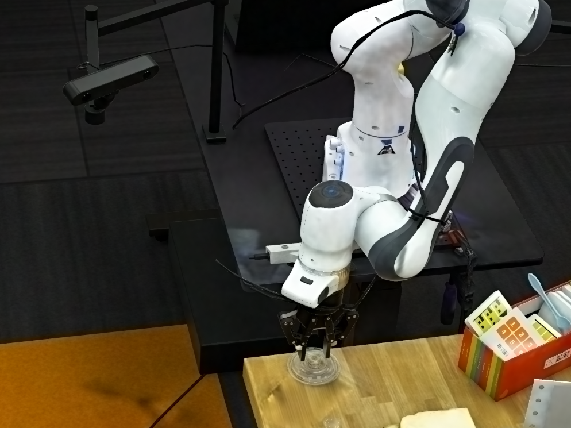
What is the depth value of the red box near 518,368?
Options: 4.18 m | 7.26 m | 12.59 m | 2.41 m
2.41 m
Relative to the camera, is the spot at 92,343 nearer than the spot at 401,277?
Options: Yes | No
No
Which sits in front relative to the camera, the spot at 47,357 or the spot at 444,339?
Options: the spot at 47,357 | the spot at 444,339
the spot at 444,339
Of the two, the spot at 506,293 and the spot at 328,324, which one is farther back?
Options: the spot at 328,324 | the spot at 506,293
the spot at 506,293
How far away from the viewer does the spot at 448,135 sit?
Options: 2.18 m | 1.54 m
2.18 m
